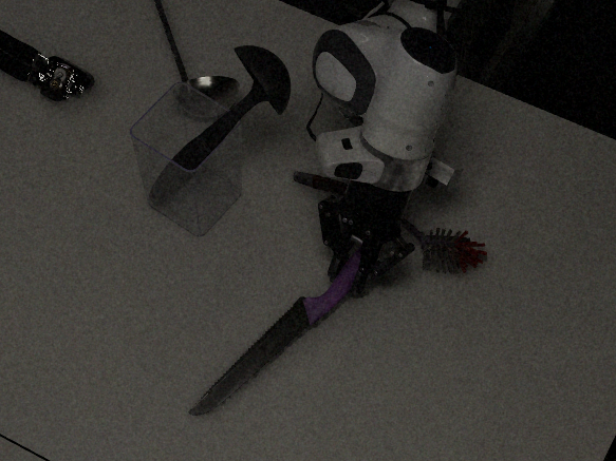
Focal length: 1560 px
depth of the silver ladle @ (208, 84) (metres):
2.0
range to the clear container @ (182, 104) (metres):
2.0
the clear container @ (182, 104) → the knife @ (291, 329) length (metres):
0.3
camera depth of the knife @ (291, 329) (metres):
1.9
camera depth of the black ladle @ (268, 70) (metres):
1.8
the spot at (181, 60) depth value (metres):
2.2
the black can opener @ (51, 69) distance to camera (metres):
2.1
